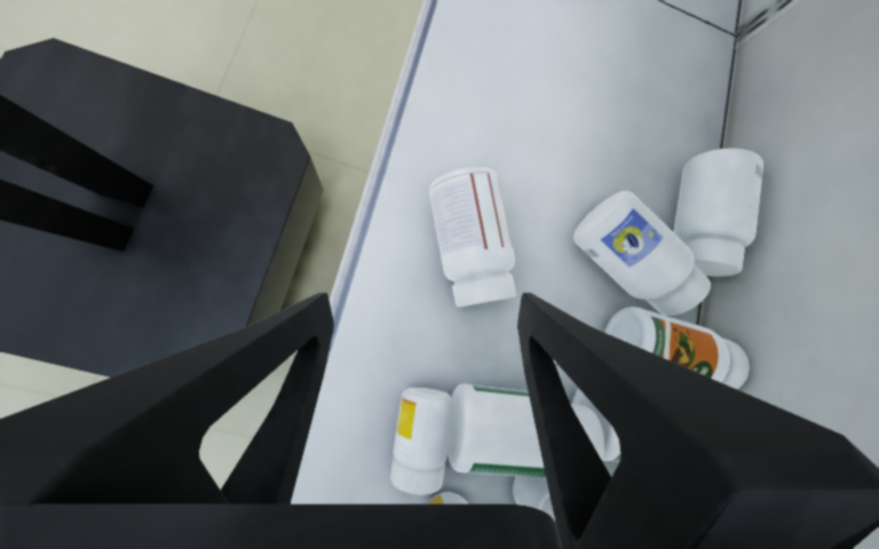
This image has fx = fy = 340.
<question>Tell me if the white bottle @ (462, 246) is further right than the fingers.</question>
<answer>yep</answer>
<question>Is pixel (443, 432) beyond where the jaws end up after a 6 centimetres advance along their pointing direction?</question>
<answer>nope</answer>
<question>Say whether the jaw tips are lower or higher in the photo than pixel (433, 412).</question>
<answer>higher</answer>
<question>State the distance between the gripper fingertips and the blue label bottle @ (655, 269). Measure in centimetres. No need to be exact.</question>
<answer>roughly 19 centimetres</answer>
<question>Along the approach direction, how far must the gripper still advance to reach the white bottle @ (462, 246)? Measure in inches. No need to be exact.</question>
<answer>roughly 4 inches</answer>
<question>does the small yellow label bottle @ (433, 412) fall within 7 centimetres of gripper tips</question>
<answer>nope</answer>
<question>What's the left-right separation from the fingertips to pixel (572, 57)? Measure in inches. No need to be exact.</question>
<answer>5 inches right</answer>
